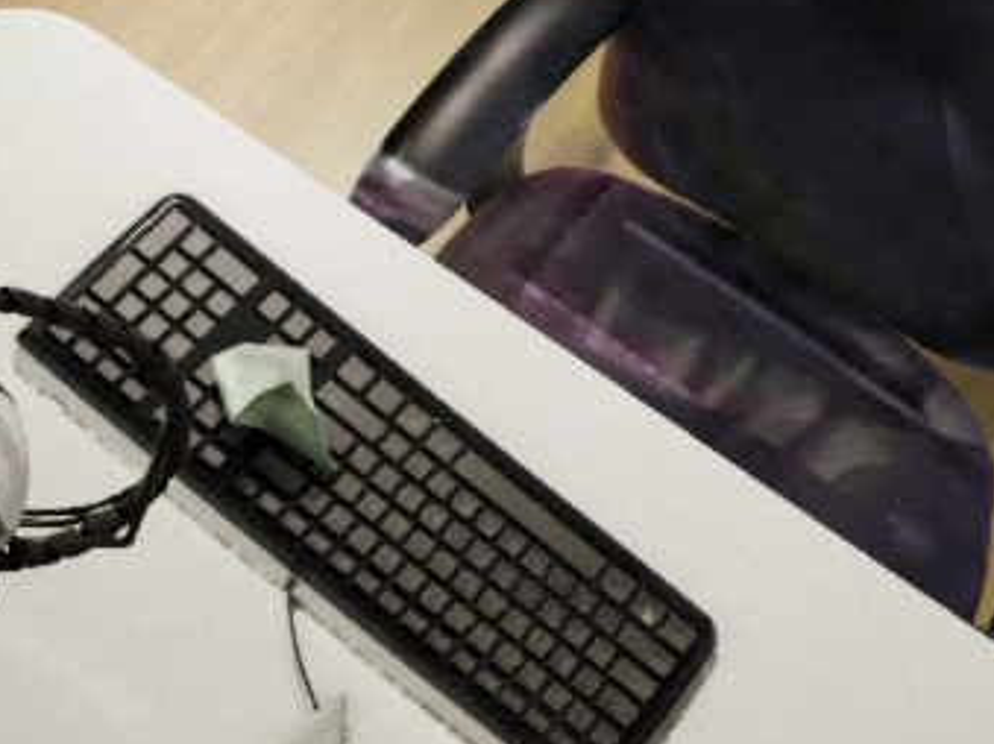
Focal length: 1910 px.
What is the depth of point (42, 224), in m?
1.22
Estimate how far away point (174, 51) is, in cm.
203.5
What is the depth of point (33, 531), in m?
1.15
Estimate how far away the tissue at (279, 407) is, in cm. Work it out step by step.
Real span ~ 5.1 cm
Opposite edges: (229, 418), (313, 401)
Span in pixels = sqrt((313 - 229)**2 + (418 - 401)**2) = 86 px
Distance = focal length * real span / span in pixels = 1910 * 5.1 / 86 = 113.3 cm
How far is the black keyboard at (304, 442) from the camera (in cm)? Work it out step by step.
Real span ~ 45.8 cm
Opposite edges: (88, 264), (653, 732)
Span in pixels = sqrt((653 - 88)**2 + (732 - 264)**2) = 734 px
Distance = focal length * real span / span in pixels = 1910 * 45.8 / 734 = 119.2 cm
